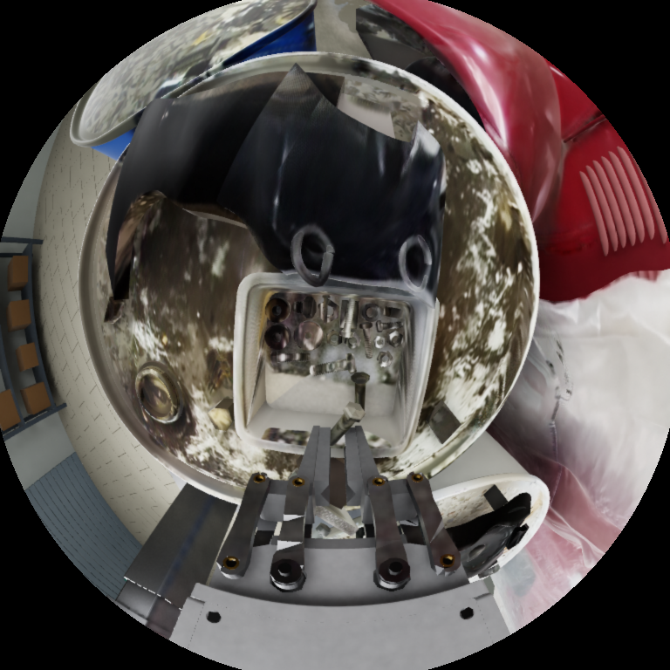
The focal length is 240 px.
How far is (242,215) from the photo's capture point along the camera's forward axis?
14.7 centimetres

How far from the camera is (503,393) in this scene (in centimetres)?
21.6

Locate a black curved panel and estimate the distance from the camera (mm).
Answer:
[306, 138], 118 mm

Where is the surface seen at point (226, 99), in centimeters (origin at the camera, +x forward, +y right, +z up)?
(12.3, -9.6, 20.9)

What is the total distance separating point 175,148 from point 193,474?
0.373 m

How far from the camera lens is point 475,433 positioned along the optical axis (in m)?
0.224

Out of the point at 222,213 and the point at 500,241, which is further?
the point at 500,241

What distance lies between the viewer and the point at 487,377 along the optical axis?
8.91 inches

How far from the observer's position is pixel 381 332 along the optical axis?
20.9 cm

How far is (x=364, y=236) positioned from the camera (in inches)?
5.21

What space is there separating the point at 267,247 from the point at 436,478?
0.345 m

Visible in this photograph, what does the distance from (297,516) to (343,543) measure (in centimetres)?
2.2

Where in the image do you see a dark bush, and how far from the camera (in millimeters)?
[285,334], 195 millimeters

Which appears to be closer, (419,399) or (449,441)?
(419,399)

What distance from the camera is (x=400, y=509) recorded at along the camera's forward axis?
94 millimetres

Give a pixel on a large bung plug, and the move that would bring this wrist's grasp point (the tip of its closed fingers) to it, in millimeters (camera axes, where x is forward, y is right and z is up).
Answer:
(153, 388), offset (64, -217, 12)

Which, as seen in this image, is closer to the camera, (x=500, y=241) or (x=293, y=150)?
(x=293, y=150)

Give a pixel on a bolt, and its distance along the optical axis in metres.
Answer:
(350, 417), 0.136 metres

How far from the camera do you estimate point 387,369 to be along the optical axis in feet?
0.706

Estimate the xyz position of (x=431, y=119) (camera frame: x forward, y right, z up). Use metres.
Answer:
(0.177, 0.109, 0.243)

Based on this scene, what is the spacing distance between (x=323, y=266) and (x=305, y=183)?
0.054 metres
